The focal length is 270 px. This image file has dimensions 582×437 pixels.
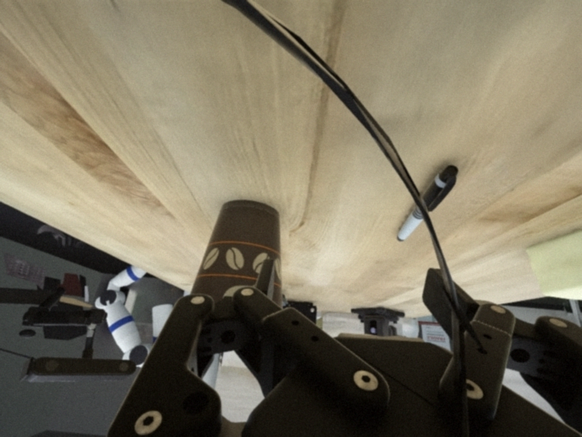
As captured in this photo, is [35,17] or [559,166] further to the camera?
[559,166]

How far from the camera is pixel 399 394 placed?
2.86 inches

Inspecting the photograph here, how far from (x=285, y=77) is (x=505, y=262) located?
1.246 feet

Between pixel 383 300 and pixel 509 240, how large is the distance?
48.0cm

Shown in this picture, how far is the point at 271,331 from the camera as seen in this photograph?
8.9 centimetres

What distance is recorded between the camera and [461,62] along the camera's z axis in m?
0.117

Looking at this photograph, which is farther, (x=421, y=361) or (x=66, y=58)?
(x=66, y=58)

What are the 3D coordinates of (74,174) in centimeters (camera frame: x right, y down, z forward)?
(-18.5, -3.7, 23.5)

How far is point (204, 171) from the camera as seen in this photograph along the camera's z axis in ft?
0.700

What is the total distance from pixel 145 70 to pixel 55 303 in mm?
777

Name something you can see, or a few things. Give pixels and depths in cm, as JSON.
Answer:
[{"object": "black white stick", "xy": [405, 231], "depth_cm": 26.4}]

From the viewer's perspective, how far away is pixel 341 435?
0.201 feet

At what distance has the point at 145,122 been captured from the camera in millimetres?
167

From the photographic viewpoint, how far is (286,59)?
122 millimetres

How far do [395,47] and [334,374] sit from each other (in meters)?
0.122

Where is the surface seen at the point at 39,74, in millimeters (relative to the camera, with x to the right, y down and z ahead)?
(-129, -74, 141)

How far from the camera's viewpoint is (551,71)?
117 mm

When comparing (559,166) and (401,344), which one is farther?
(559,166)
